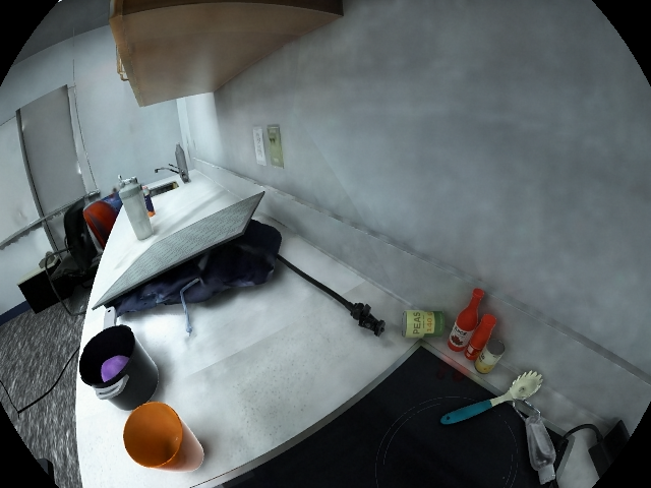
sensor-to-shaker bottle seen at (129, 197) distance: 64 cm
closer one (the dark crumpled clothing seen at (261, 247), the orange cup seen at (162, 434)): the orange cup
spatial distance the dark crumpled clothing seen at (261, 247) to the shaker bottle seen at (129, 197): 55 cm
the flat rectangular board seen at (191, 239) → the can seen at (428, 319) length: 52 cm
the black pot seen at (127, 393) / the orange cup seen at (162, 434) distance: 8 cm
the surface at (148, 44) camera range: 24 cm
the red bottle seen at (482, 330) distance to camera: 27 cm
nearest pick (the black pot seen at (127, 393), the flat rectangular board seen at (191, 239)): the black pot
